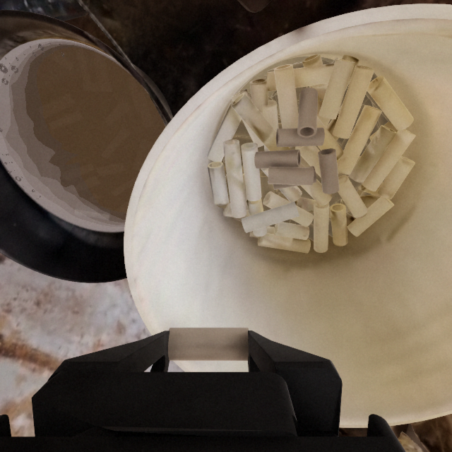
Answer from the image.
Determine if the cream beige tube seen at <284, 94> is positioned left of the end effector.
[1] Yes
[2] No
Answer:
[2] No
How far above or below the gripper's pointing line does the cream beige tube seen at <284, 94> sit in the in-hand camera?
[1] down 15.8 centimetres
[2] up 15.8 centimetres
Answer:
[2] up 15.8 centimetres
